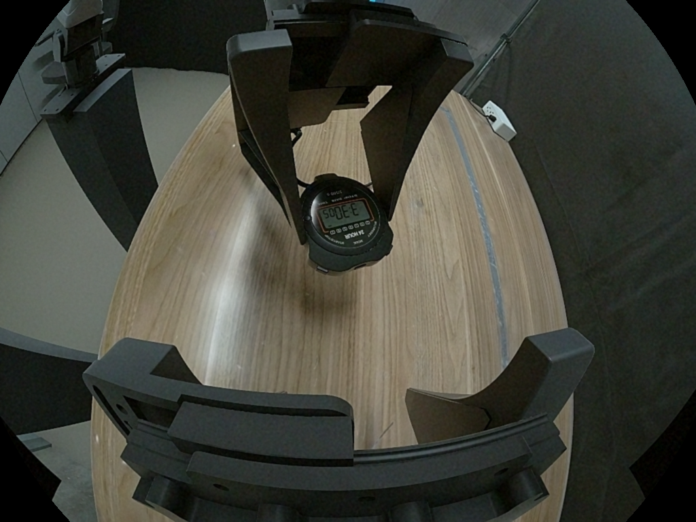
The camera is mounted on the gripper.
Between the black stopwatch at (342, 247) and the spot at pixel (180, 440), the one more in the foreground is the spot at pixel (180, 440).
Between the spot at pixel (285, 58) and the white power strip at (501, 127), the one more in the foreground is the spot at pixel (285, 58).
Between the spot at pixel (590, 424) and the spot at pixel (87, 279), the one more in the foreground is the spot at pixel (590, 424).
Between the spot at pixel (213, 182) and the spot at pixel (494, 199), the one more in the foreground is the spot at pixel (213, 182).
